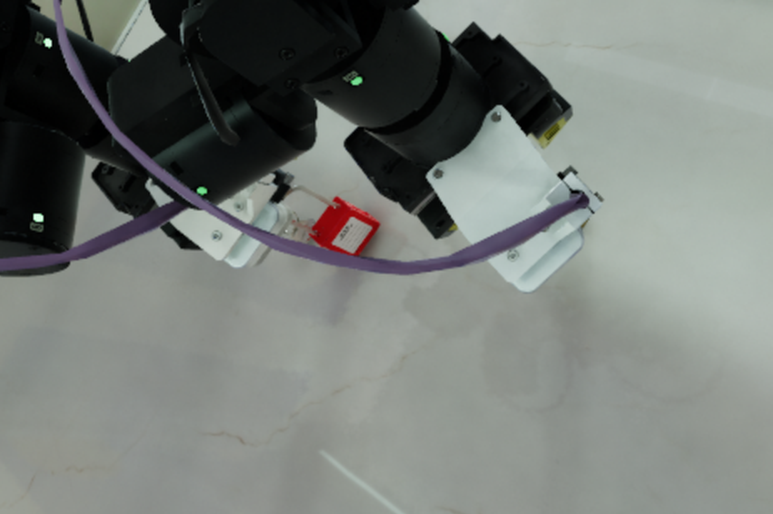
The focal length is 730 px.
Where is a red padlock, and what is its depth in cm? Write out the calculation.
Position in the image: (339, 224)
Endpoints: (315, 240), (339, 197)
Size in pixels = √((339 - 315)² + (240 - 197)²) = 49 px
True size ≈ 3.9 cm
Distance from the camera = focal length × true size / size in pixels = 730 × 3.9 / 49 = 58.1 cm
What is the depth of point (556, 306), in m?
0.521
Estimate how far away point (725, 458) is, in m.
0.440
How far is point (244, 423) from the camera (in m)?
0.608
